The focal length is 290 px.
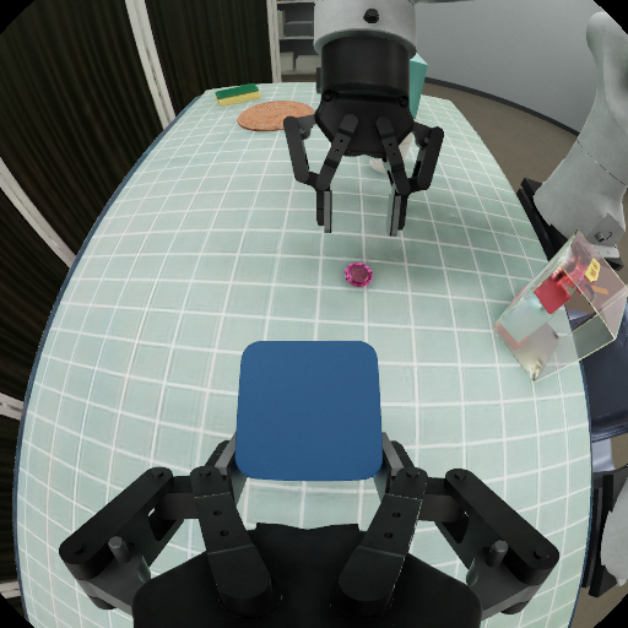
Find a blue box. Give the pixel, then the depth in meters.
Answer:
[296,385], 0.121 meters

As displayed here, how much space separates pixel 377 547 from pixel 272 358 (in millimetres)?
88

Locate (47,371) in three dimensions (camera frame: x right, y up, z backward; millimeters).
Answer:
(-335, -72, -249)

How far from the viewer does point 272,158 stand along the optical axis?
0.41m

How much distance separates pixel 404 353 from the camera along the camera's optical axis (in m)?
0.27

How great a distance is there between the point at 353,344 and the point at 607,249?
566mm

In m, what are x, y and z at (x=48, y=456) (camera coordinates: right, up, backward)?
(-0.303, -0.163, -0.202)

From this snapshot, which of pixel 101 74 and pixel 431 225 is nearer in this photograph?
pixel 431 225

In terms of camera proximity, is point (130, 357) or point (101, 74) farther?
point (101, 74)

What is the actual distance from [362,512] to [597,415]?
454 millimetres

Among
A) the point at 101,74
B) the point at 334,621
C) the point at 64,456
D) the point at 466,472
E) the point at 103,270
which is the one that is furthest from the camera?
the point at 101,74

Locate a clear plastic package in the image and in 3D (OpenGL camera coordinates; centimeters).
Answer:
(586, 319), at (22.2, -0.4, -16.1)

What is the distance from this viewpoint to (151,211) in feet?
1.20

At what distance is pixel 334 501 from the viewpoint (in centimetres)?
20.5

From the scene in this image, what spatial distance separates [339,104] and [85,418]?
388 millimetres

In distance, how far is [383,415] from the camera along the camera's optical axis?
239mm

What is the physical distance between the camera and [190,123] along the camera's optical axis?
50.5 centimetres

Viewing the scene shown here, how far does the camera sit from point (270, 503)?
0.20m

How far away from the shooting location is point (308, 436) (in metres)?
0.11
